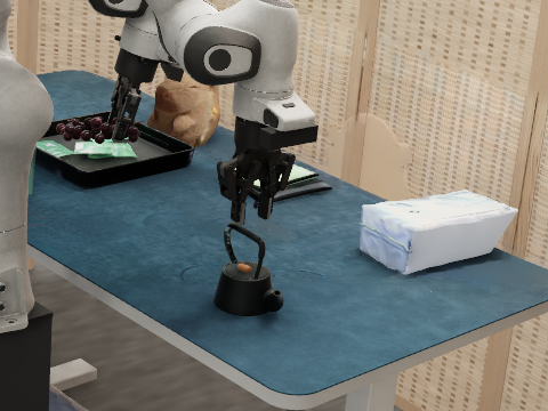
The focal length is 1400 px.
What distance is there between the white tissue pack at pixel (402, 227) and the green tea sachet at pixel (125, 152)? My estimate is 67 cm.
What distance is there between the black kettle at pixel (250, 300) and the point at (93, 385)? My estimate is 133 cm.
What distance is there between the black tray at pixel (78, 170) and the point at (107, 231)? My estimate is 21 cm.
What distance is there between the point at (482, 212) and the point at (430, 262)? My estimate is 13 cm.
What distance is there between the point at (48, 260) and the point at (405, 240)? My estimate is 59 cm.
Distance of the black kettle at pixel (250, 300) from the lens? Close to 213 cm.
